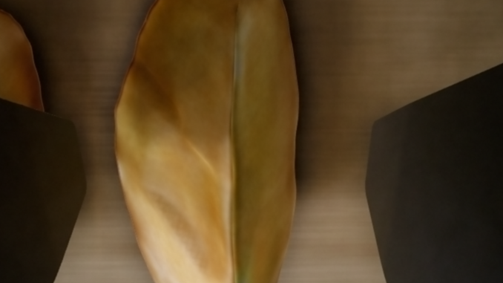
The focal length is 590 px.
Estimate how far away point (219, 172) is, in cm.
7.2
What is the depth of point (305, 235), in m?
0.105
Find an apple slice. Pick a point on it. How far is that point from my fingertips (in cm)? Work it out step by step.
Where the fingertips would meet: at (225, 152), depth ≈ 7.9 cm
Apple slice: at (185, 100), depth ≈ 7.2 cm
Forward = object depth - fingertip depth = 7.2 - 7.9 = -0.7 cm
Right of the fingertips ≈ -0.4 cm
Down from the fingertips ≈ -0.7 cm
Distance = √(forward² + right² + down²) = √((-0.7)² + (-0.4)² + (-0.7)²) = 1.1 cm
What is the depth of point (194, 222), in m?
0.083
